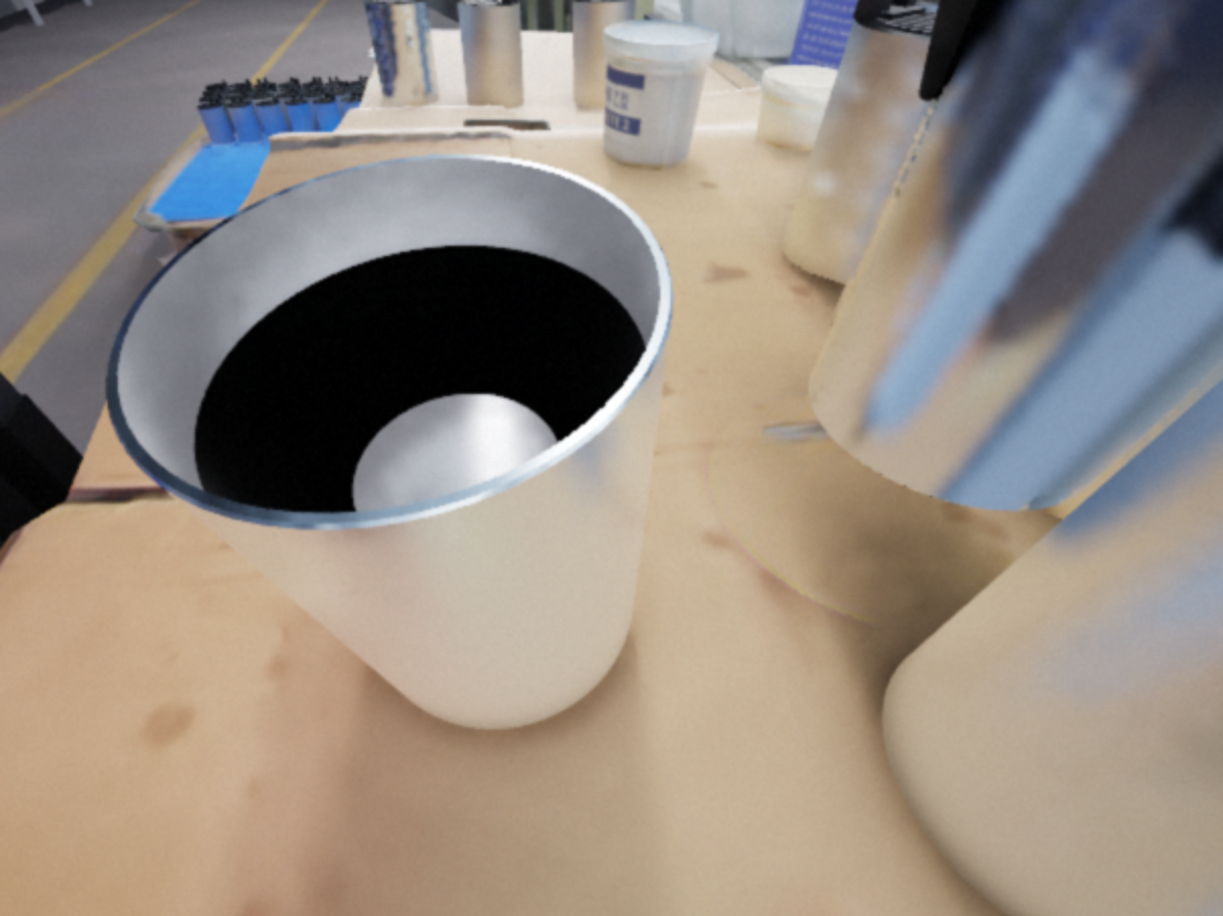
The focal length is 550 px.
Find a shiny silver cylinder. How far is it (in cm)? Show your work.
Position in the image: (393, 39)
Edge pixels: (373, 51), (432, 39)
Span in the image = sqrt((432 - 373)^2 + (51 - 39)^2) = 60 px
Real span ≈ 8.2 cm
Distance = focal length * real span / span in the image = 550 * 8.2 / 60 = 75.2 cm
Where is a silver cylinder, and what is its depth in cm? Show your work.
Position in the image: (498, 27)
Edge pixels: (463, 51), (521, 45)
Span in the image = sqrt((521 - 463)^2 + (51 - 45)^2) = 58 px
Real span ≈ 8.0 cm
Distance = focal length * real span / span in the image = 550 * 8.0 / 58 = 75.9 cm
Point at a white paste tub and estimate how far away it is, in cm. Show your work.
Position in the image: (640, 100)
Edge pixels: (605, 95), (700, 95)
Span in the image = 700 - 605 = 95 px
Real span ≈ 7.2 cm
Distance = focal length * real span / span in the image = 550 * 7.2 / 95 = 41.7 cm
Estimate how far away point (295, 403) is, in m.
0.123
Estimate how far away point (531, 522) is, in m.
0.070
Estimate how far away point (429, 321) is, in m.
0.133
